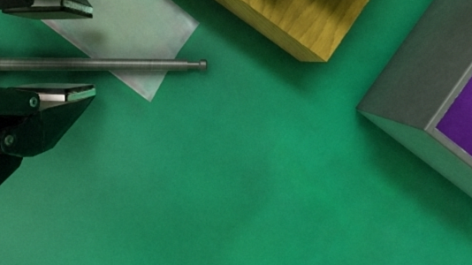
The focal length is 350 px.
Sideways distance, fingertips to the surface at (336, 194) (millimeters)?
The left/right displacement of the surface at (336, 194) relative to the tool tip is 132 millimeters right.
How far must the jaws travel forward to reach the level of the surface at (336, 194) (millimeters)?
Counting only the direction the gripper points, the surface at (336, 194) is ahead of the jaw tips by 44 millimeters.
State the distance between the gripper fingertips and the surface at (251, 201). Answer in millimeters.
The Euclidean distance from the gripper fingertips to the surface at (251, 201) is 122 millimeters.
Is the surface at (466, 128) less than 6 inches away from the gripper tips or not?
Nope.
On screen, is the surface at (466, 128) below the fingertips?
Yep.
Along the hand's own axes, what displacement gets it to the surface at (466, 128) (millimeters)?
Using the gripper's own axes, the move from the fingertips to the surface at (466, 128) is 207 millimeters right, 44 millimeters down and 55 millimeters forward.
